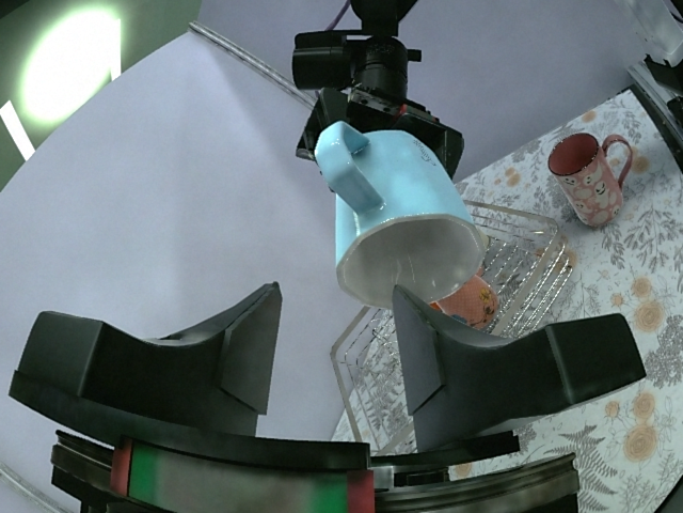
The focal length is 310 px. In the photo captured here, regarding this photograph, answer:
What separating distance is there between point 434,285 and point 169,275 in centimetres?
53.0

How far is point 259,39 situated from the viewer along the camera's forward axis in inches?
27.82

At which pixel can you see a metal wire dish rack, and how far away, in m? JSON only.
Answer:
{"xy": [504, 210], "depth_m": 0.415}

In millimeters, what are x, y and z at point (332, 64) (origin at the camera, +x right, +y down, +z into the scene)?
(-9, -196, 270)

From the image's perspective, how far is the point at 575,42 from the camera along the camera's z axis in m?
0.41

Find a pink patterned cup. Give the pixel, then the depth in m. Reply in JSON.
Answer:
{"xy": [578, 162], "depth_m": 0.362}

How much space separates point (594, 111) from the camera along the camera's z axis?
0.44m

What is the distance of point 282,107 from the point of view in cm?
79.3

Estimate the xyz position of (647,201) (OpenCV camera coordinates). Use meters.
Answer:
(0.444, -0.080, 0.280)

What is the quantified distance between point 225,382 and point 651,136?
2.113ft

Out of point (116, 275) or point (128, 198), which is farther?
point (128, 198)

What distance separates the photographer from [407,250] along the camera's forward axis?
21.9cm

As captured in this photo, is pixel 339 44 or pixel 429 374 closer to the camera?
pixel 429 374

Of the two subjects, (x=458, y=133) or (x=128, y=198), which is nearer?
(x=458, y=133)

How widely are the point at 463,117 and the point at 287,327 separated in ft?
2.25

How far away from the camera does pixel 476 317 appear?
41.7cm

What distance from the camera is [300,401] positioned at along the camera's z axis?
1.977 ft

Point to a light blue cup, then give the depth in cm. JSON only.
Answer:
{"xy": [399, 179], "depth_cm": 15.2}

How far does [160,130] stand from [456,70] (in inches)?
28.42

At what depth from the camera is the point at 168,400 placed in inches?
2.02
